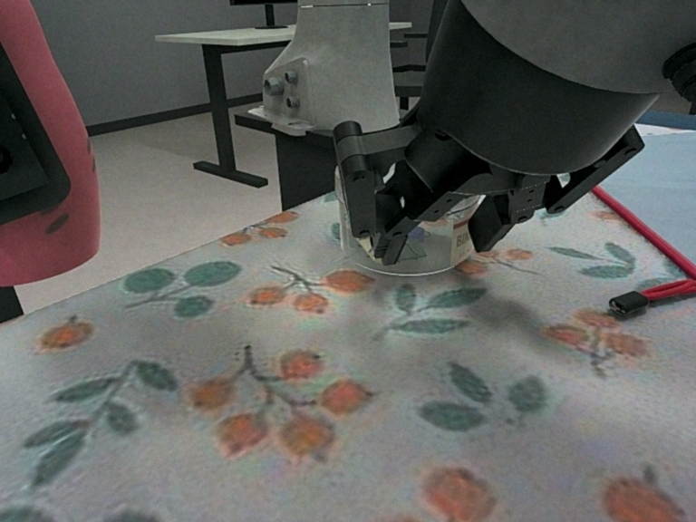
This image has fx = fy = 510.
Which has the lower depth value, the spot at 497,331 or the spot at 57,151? the spot at 57,151
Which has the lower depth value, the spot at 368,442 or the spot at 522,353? the spot at 368,442
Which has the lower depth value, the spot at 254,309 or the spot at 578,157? the spot at 578,157
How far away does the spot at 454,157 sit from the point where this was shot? approx. 20.1 cm
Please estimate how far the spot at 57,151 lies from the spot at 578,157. approx. 15.2 cm
